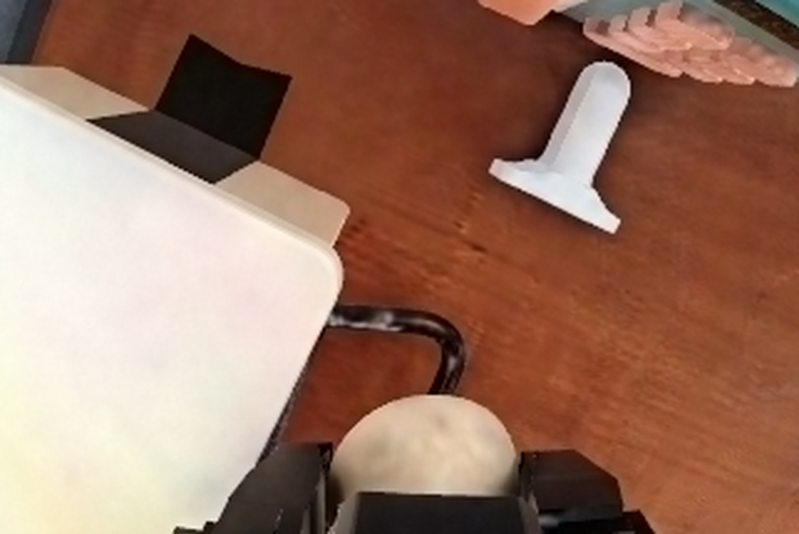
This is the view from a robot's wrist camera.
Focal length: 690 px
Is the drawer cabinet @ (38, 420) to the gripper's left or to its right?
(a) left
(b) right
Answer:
(a) left
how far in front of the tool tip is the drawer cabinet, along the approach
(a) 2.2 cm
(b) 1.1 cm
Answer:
(b) 1.1 cm
